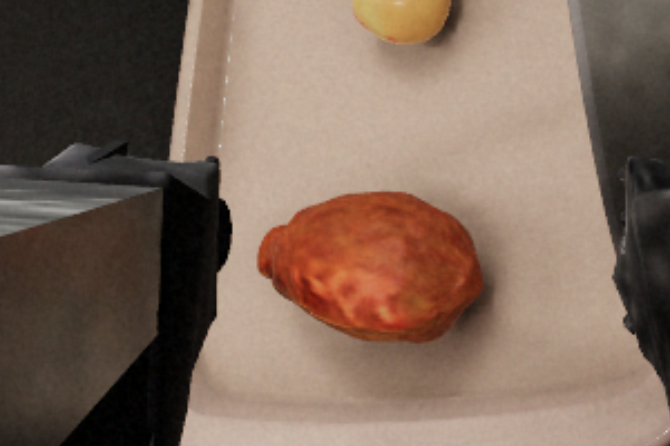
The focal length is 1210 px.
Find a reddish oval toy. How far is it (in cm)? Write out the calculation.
Location: (371, 248)
Edge pixels: (369, 192), (369, 340)
Size in pixels = 340 − 192 = 148 px
Physical size ≈ 3.2 cm
Depth = focal length × physical size / size in pixels = 1210 × 3.2 / 148 = 26.2 cm
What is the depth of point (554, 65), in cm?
28.0
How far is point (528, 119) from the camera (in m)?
0.280
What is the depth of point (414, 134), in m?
0.299
